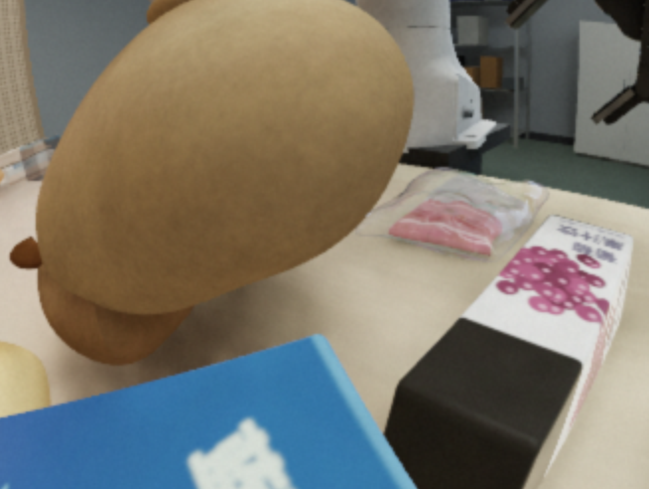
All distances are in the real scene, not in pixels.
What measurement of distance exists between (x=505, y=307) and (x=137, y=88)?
13.4cm

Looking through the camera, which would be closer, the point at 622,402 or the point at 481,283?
the point at 622,402

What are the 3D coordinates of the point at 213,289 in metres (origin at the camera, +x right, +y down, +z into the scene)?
(-0.035, 0.014, 0.126)

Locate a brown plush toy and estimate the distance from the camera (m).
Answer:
(209, 177), 0.100 m

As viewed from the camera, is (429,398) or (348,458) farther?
(429,398)

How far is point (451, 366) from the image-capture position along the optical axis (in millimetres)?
102

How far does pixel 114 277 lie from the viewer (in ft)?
0.409

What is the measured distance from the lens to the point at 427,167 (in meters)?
0.430

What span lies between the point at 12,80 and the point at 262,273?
1675 mm

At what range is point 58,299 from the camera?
0.485 feet

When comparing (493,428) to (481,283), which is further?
(481,283)

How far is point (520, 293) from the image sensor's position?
0.127 metres

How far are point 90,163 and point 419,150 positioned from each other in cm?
36.6

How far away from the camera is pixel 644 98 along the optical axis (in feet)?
0.656

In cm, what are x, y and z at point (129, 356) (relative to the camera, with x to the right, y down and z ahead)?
(-8.2, 4.5, 15.3)

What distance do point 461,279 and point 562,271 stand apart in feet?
0.306

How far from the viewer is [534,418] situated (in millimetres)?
81

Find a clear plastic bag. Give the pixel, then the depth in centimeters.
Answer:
(429, 217), 27.4 centimeters

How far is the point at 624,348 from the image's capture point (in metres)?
0.151
